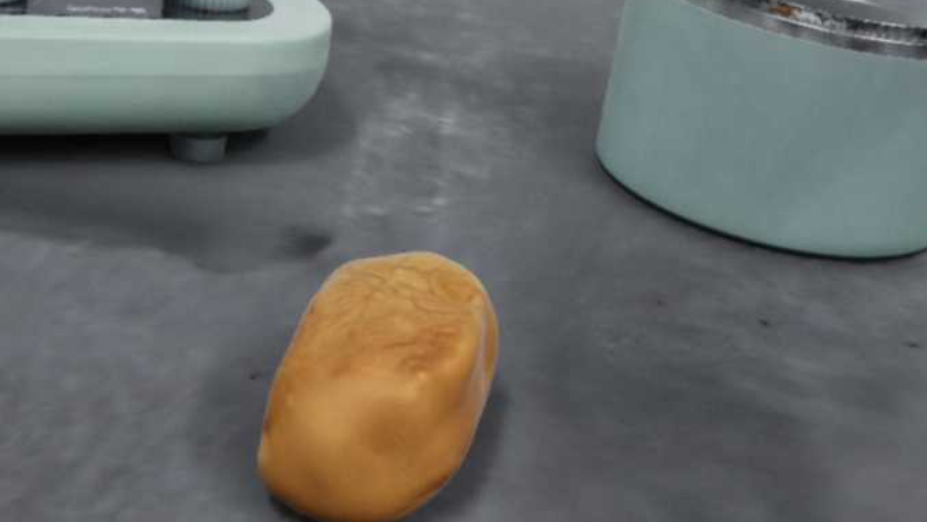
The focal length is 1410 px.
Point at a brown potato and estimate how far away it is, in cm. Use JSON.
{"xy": [362, 359], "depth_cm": 33.5}
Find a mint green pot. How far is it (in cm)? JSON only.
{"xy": [782, 137], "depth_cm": 53.4}
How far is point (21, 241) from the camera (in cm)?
46.7
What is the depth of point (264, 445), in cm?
34.5
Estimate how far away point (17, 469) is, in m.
0.356
